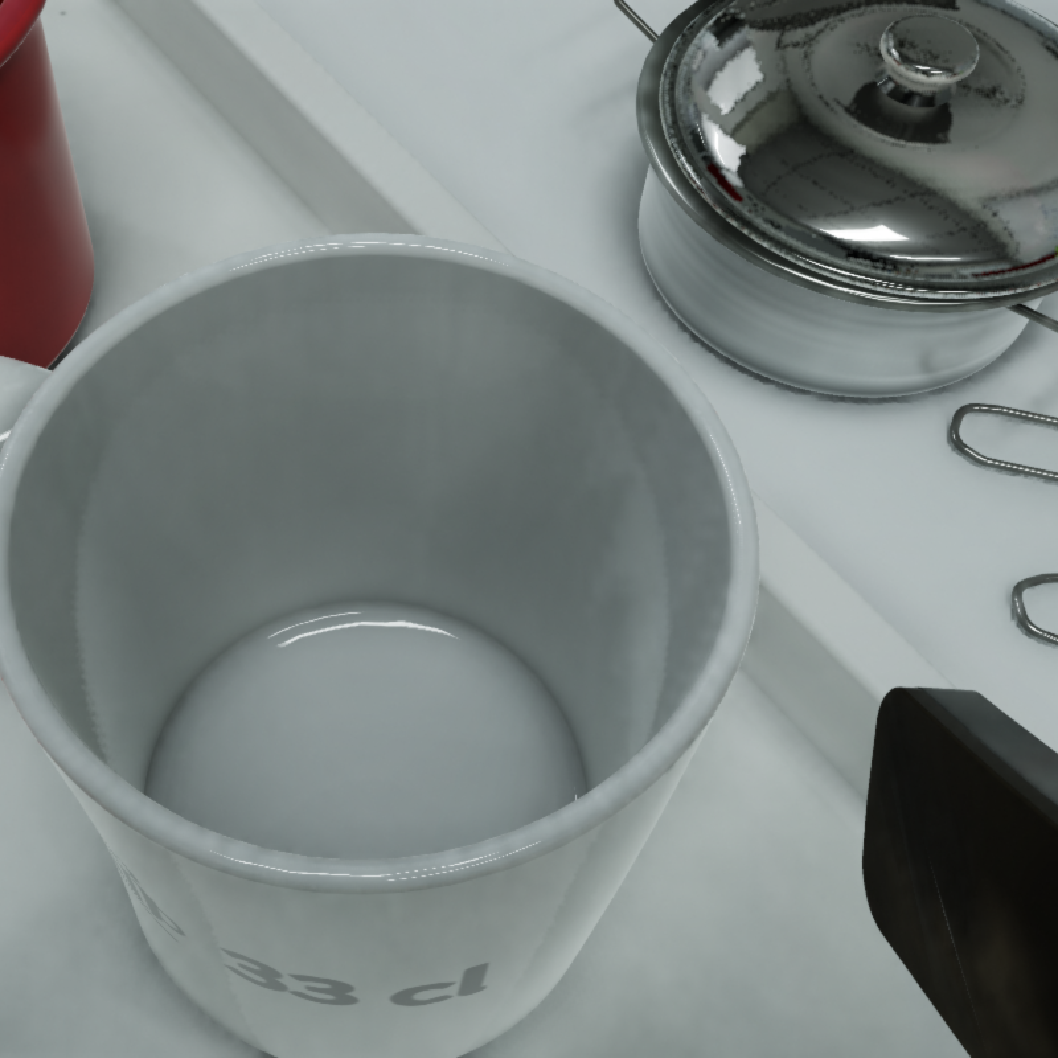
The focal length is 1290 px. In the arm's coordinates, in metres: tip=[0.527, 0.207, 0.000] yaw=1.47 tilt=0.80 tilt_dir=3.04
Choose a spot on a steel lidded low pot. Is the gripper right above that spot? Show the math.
Steel lidded low pot: pixel (815, 314)
Spot straight below the gripper: (373, 950)
Error right in the picture ≈ 0.086 m
Error up in the picture ≈ 0.118 m
Picture right, in the arm's axes = (cos(yaw), sin(yaw)) = (cos(1.47), sin(1.47)) = (0.101, 0.995)
Picture up, in the arm's axes = (-sin(yaw), cos(yaw)) = (-0.995, 0.101)
Move = error right × picture right + error up × picture up = 0.086 × (0.101, 0.995) + 0.118 × (-0.995, 0.101) = (-0.109, 0.097) m
Target = tip + move = (0.527, 0.207) + (-0.109, 0.097) = (0.418, 0.304) m
Distance to move = √((-0.109)² + 0.097²) = 0.146 m
Lined up (within 0.02 m)? 0.146 ≥ 0.02, so no
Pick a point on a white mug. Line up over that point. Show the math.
White mug: pixel (294, 680)
Spot straight below the gripper: (373, 950)
Error right in the picture ≈ -0.014 m
Error up in the picture ≈ 0.046 m
Picture right, in the arm's axes = (cos(yaw), sin(yaw)) = (cos(1.47), sin(1.47)) = (0.101, 0.995)
Picture up, in the arm's axes = (-sin(yaw), cos(yaw)) = (-0.995, 0.101)
Move = error right × picture right + error up × picture up = -0.014 × (0.101, 0.995) + 0.046 × (-0.995, 0.101) = (-0.047, -0.009) m
Target = tip + move = (0.527, 0.207) + (-0.047, -0.009) = (0.480, 0.198) m
Distance to move = √((-0.047)² + (-0.009)²) = 0.048 m
Lined up before moving (within 0.02 m)? 0.048 ≥ 0.02, so no
